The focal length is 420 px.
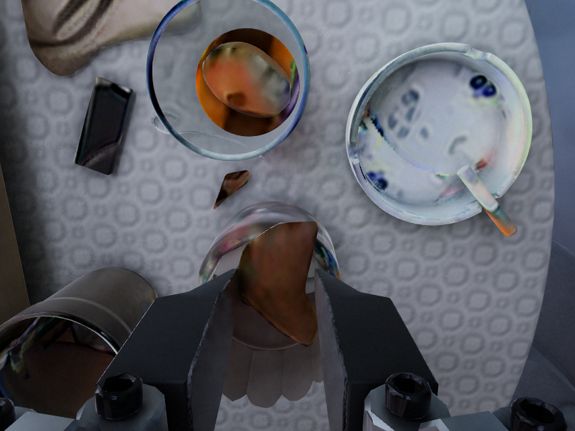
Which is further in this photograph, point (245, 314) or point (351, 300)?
point (245, 314)

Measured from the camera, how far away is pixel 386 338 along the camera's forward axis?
0.07 metres

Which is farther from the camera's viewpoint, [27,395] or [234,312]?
[27,395]

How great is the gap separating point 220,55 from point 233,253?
0.299 feet

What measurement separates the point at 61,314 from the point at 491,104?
23.9cm

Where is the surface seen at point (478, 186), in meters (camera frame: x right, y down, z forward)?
(0.097, -0.015, 0.212)

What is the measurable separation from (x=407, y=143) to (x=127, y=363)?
0.20 meters

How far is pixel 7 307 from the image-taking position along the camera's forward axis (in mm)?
231

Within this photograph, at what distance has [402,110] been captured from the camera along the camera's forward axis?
0.23 metres

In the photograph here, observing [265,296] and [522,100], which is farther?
[522,100]

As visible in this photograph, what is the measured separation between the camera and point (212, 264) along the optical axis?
0.20m

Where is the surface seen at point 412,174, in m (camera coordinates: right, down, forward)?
(0.070, -0.023, 0.235)

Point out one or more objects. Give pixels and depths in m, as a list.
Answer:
- white ashtray (409, 132): 0.229 m
- cigarette (500, 223): 0.218 m

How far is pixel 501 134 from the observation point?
22.7 cm

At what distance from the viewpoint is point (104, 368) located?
253 millimetres

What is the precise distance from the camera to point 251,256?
110 millimetres

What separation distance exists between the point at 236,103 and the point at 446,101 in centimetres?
11.2

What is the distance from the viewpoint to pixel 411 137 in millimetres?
229
